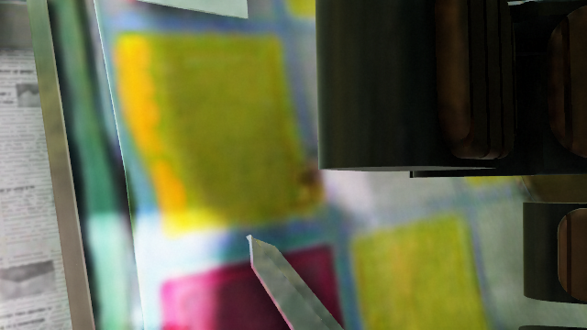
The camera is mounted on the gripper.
So is the surface at [253, 258] further from the camera than 5.2 centimetres, would you say? Reply YES or NO.
YES.

how far the surface at [11, 28] from the surface at [550, 141]
Approx. 45.3 centimetres.

For the surface at [539, 107] and the surface at [271, 267], which is farther from the camera?
The surface at [271, 267].

From where this photo was taken, how far away is the surface at [11, 28]?
Approx. 42.8 centimetres.

The surface at [416, 172] is how far from the camera?
Approx. 7.3 centimetres.

depth of the surface at [531, 134]
Approx. 6.6 centimetres.

Kindly provide the distance between the surface at [539, 107] and the surface at [531, 134].
Approx. 0.3 centimetres.

How far is the surface at [550, 141] from me, looking through this camera?
Approx. 6.5 centimetres.

